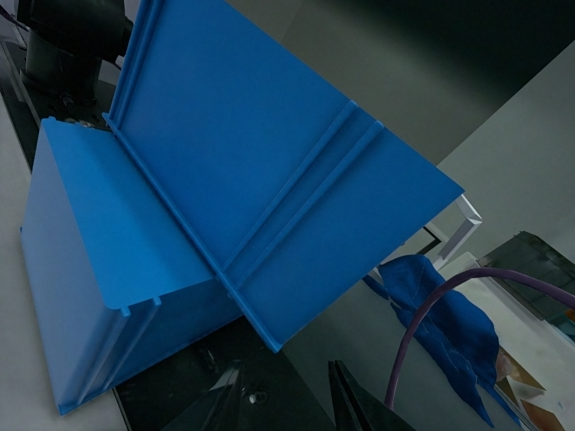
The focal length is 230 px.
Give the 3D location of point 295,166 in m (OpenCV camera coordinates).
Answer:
(0.003, -0.021, 0.096)

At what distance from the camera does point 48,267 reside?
0.132 meters

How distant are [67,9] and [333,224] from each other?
0.333 metres

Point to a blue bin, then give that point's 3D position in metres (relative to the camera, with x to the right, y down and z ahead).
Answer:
(89, 248), at (-0.085, 0.014, 0.097)

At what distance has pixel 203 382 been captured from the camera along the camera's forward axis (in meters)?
0.181

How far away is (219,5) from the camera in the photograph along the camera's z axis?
0.107 metres

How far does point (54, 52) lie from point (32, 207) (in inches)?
8.58

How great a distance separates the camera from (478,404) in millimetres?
391

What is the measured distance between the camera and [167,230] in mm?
129

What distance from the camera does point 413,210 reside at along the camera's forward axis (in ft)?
0.252

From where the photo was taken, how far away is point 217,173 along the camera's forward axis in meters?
0.118

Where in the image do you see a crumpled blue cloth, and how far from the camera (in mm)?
(462,358), 449 mm

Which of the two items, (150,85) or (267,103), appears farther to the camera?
(150,85)

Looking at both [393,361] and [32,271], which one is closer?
[32,271]

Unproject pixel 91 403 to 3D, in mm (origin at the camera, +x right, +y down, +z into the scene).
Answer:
(-122, 117, 141)

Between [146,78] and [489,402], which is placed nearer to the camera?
[146,78]

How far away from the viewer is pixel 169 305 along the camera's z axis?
115mm

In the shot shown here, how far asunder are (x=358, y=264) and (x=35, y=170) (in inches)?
7.91

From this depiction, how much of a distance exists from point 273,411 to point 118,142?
24.8 cm
